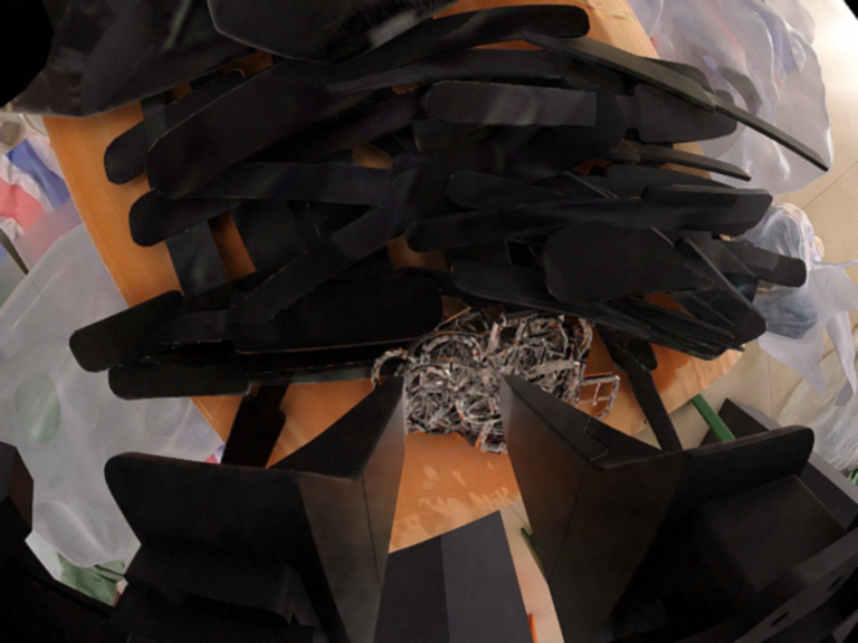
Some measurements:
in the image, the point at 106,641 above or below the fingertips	below
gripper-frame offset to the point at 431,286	left: 6 millimeters; up: 29 millimeters; forward: 9 millimeters
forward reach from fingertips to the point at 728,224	8 millimeters
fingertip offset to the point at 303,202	left: 45 millimeters; up: 52 millimeters; forward: 25 millimeters
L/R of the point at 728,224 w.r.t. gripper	right
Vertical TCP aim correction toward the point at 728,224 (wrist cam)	up
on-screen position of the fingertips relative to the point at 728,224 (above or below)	below
